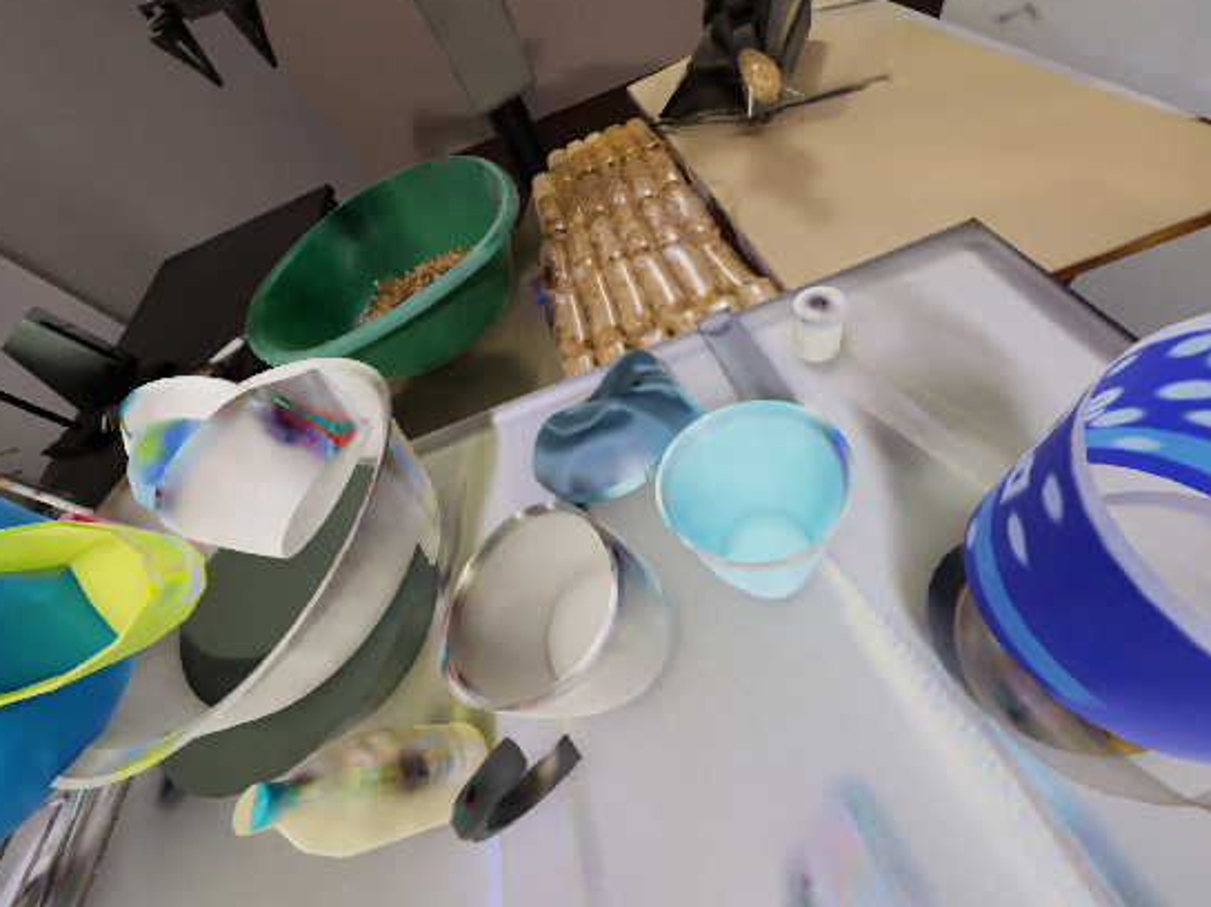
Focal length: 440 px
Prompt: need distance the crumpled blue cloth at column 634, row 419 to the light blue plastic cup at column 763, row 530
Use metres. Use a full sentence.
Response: The segment joining the crumpled blue cloth at column 634, row 419 and the light blue plastic cup at column 763, row 530 has a length of 0.116 m.

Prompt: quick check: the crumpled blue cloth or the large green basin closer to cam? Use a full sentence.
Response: Between the crumpled blue cloth and the large green basin, the one closer to the camera is the crumpled blue cloth.

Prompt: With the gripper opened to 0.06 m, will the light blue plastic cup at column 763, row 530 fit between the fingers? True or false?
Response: false

